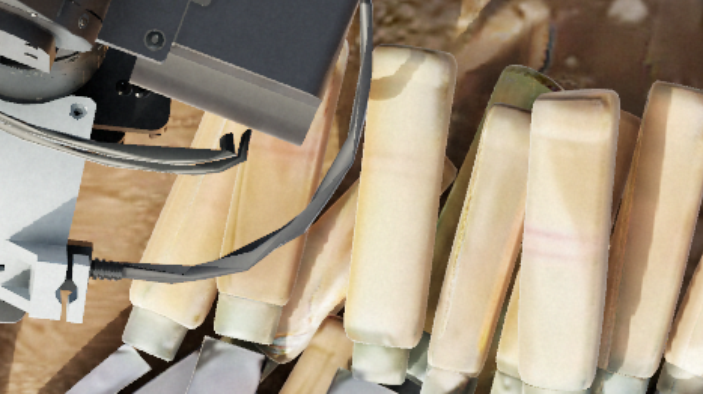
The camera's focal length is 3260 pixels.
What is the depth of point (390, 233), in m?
1.139
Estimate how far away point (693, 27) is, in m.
1.225
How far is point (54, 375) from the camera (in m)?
1.197
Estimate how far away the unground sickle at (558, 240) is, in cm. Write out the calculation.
Real size: about 2.9 cm
Edges: (524, 238), (609, 244)
Size in the image = sqrt((609 - 524)^2 + (244 - 238)^2) = 85 px
Depth = focal length * real size / size in the image = 3260 * 2.9 / 85 = 111.2 cm
